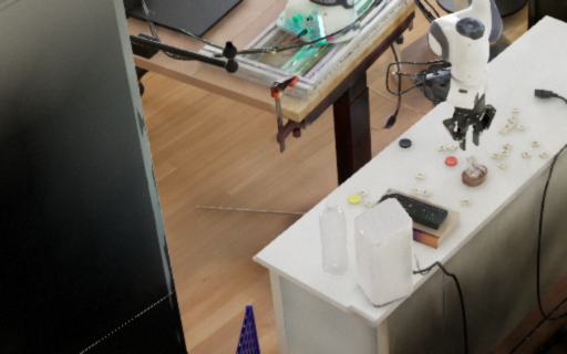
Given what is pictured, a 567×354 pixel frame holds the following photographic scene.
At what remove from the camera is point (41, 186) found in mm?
2176

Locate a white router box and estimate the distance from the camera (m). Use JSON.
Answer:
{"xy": [389, 232], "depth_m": 3.020}

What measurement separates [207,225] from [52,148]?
2.18m

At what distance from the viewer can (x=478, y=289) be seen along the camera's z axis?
347.4cm

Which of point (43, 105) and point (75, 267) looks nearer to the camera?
point (43, 105)

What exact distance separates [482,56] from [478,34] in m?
0.06

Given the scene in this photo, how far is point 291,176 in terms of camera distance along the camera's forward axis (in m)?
4.47

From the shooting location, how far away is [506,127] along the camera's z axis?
140.78 inches

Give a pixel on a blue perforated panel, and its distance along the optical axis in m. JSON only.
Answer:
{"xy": [251, 340], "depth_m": 3.719}

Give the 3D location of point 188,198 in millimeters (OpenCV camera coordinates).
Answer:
(-297, 68, 4428)

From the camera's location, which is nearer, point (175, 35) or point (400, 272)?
point (400, 272)

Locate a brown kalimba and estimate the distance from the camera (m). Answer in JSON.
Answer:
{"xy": [470, 179], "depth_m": 3.412}

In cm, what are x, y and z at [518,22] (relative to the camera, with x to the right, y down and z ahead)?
(83.7, -54.9, 501.6)

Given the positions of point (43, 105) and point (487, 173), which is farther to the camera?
point (487, 173)

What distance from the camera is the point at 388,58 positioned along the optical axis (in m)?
4.76

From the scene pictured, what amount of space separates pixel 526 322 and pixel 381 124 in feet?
3.25

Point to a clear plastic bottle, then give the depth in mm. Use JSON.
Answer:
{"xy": [332, 229], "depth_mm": 3121}

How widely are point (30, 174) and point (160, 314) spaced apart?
0.48 meters

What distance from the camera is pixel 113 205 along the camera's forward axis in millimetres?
2311

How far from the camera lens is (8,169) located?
211.2 centimetres

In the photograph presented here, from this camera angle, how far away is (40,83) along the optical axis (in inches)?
82.10
